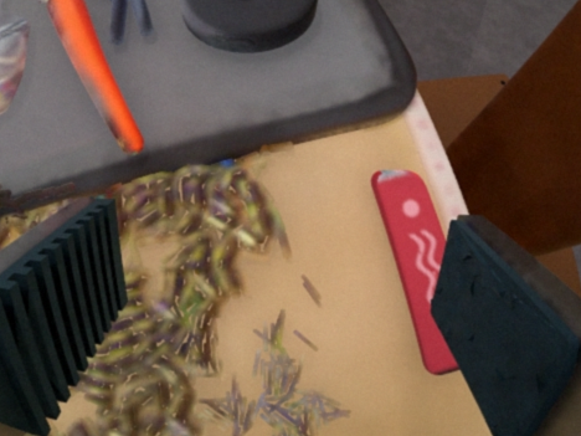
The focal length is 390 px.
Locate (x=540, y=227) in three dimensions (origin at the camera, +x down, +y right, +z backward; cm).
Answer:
(0.8, 19.3, -26.3)

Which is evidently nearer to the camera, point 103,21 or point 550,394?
point 550,394

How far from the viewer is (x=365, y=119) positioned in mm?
154

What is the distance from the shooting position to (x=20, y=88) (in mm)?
148

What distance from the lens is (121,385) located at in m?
0.125

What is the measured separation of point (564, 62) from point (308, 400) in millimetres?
245

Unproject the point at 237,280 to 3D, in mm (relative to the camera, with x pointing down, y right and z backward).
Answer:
(22, -19, -137)

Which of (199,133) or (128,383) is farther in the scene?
(199,133)

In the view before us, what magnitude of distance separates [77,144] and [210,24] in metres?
0.074

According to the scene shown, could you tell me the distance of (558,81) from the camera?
0.209 metres

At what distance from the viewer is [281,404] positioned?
0.129m

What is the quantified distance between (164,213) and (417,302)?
9.7cm

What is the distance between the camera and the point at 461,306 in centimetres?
6.7

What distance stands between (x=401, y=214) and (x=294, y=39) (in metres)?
0.087

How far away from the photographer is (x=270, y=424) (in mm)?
127

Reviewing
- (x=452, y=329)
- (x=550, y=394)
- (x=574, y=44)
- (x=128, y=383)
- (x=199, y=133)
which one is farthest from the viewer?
(x=574, y=44)

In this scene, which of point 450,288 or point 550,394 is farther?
point 450,288

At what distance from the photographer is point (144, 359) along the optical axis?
0.420 feet

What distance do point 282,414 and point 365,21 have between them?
0.560 feet

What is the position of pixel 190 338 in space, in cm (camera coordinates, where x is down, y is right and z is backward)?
(4.3, -3.5, -13.3)

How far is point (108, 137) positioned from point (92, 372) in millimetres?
92

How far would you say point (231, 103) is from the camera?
15.3 centimetres

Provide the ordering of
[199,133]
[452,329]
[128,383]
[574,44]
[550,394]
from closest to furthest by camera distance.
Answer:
[550,394]
[452,329]
[128,383]
[199,133]
[574,44]
